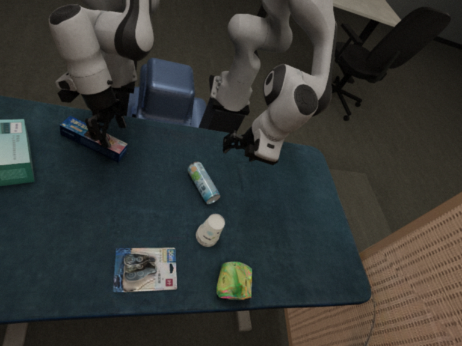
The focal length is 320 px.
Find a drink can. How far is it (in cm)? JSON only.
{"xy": [201, 185], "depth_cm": 106.5}
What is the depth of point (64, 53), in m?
0.693
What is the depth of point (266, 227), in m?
1.111
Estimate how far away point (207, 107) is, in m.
1.519
